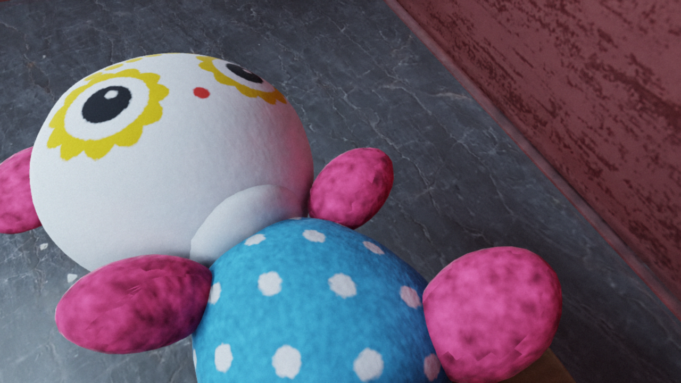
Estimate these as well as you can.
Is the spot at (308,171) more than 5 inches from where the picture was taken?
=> yes
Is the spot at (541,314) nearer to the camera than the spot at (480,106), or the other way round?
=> the spot at (541,314)
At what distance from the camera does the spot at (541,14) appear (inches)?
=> approx. 17.2 inches
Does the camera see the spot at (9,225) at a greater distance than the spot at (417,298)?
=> yes
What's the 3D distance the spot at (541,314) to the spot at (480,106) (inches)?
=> approx. 17.8 inches
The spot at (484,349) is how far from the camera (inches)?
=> approx. 4.5 inches
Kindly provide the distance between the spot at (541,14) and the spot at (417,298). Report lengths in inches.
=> approx. 16.3 inches
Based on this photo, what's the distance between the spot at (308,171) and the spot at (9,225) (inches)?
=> approx. 4.4 inches
